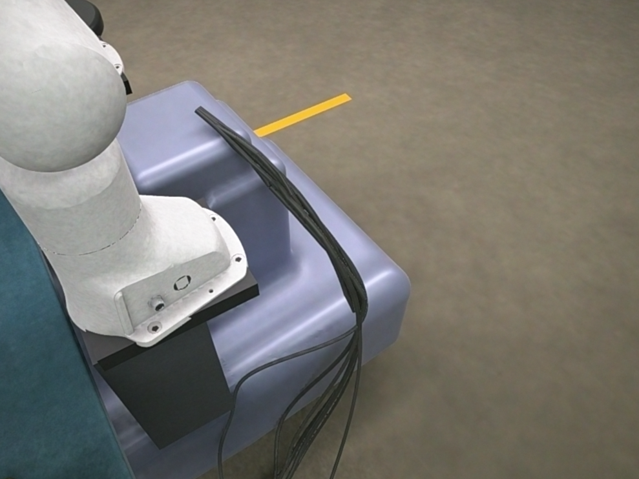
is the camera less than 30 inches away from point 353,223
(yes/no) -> no
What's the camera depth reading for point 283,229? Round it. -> 40 inches
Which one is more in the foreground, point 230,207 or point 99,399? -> point 99,399
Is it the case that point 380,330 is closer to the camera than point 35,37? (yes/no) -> no
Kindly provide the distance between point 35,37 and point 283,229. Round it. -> 28 inches
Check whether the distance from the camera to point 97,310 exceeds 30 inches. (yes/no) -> no
